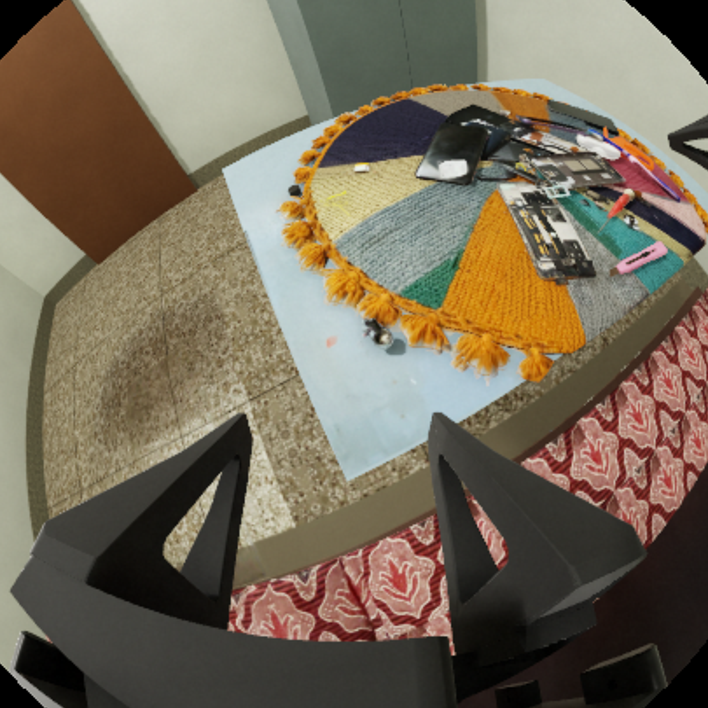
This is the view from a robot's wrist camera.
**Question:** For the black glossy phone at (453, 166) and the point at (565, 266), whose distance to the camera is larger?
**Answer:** the black glossy phone at (453, 166)

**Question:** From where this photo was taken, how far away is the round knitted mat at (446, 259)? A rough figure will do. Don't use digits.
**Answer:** twenty-eight centimetres

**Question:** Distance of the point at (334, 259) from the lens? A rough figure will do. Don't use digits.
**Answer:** thirty-one centimetres

